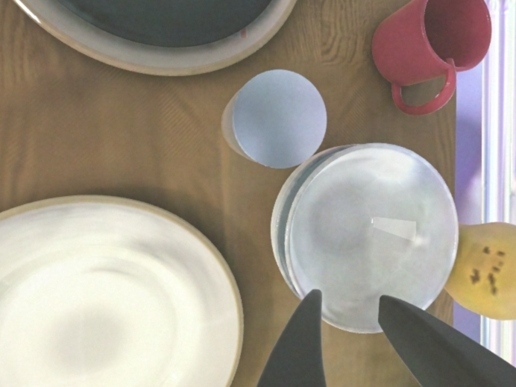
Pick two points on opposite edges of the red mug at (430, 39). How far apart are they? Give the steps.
Real span: about 8.4 cm
Edge pixels: (405, 4), (457, 76)
Span in the image = sqrt((457 - 405)^2 + (76 - 4)^2) = 89 px
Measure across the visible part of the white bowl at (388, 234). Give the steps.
Real span: about 15.3 cm
Edge pixels: (290, 278), (451, 195)
Span in the image = sqrt((451 - 290)^2 + (278 - 195)^2) = 181 px
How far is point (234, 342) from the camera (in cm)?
28.9
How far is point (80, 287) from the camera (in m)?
0.263
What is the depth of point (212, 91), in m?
0.294
